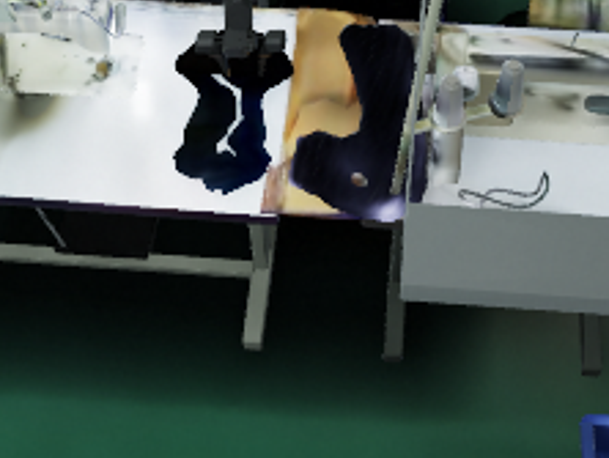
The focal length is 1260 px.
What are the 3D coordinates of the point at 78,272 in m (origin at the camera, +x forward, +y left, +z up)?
(3.437, 0.603, -0.115)

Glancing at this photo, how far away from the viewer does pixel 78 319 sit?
3.371 m

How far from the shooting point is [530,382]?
3.249 metres

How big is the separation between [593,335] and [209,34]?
1.323 meters

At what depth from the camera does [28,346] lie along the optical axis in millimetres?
3338

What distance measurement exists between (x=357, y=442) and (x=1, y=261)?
1079 millimetres

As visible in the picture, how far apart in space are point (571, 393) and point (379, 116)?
981 millimetres

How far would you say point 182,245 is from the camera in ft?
11.376

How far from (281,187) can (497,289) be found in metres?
1.655

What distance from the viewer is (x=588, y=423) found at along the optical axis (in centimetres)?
235.2

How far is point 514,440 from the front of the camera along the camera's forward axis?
3.178 metres

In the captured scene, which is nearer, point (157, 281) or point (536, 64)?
point (536, 64)

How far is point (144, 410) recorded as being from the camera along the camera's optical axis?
324.6 cm

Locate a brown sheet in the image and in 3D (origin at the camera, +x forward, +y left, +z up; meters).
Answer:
[333,105], at (2.781, -0.063, 0.272)

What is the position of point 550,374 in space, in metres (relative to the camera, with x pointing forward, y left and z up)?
(3.258, -0.631, -0.373)

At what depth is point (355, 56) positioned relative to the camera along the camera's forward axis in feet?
9.210

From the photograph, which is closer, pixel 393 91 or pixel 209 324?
pixel 393 91
